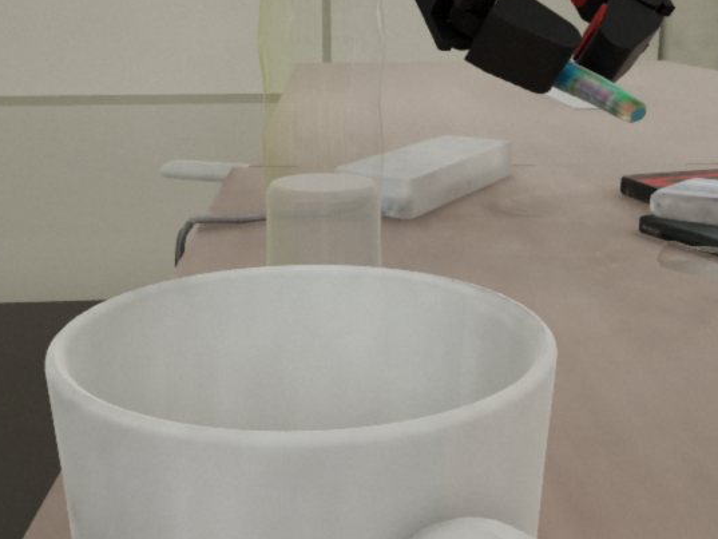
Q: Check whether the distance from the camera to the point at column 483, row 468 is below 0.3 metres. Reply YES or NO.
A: YES
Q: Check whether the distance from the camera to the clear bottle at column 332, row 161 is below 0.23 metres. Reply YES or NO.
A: NO
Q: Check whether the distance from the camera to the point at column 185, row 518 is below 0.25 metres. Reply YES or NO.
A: YES
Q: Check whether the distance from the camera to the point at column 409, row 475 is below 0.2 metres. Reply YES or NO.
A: YES
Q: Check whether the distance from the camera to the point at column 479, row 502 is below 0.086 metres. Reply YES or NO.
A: NO
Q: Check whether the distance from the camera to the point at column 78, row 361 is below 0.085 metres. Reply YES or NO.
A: NO
